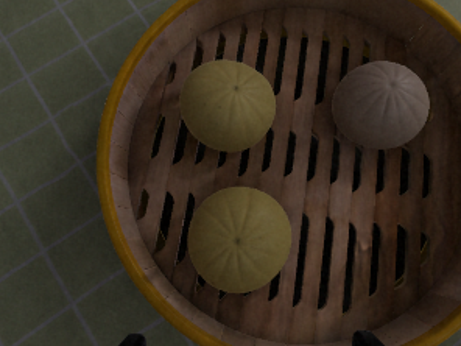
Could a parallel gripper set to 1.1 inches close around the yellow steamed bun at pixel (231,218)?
no

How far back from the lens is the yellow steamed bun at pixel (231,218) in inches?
6.5 inches

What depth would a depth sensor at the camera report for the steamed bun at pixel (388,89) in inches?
7.0 inches

